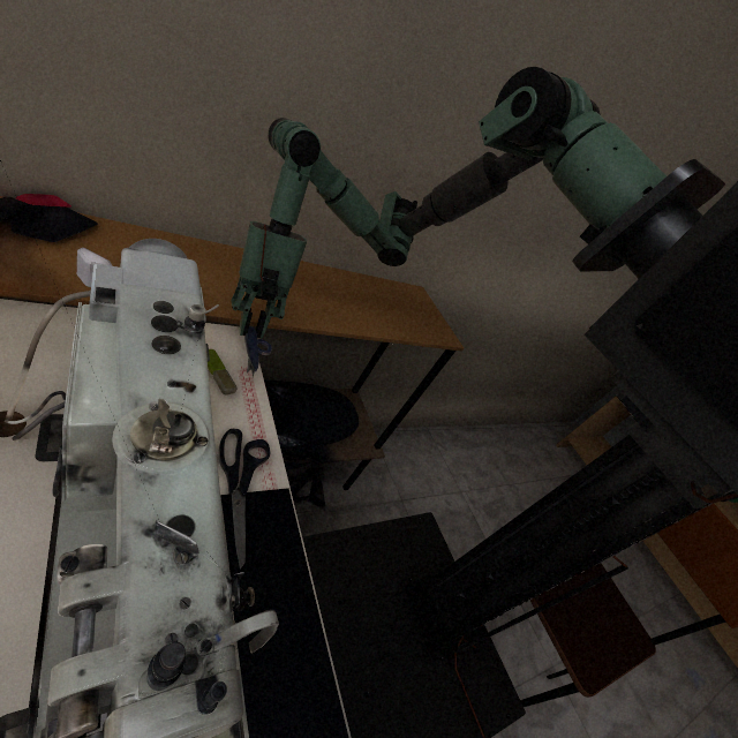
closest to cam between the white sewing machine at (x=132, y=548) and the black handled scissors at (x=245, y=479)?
white sewing machine
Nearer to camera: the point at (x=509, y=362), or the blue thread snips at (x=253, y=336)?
blue thread snips at (x=253, y=336)
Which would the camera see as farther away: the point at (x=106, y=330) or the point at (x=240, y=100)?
point at (x=240, y=100)
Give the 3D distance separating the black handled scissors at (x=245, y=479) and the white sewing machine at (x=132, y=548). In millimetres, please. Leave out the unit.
314
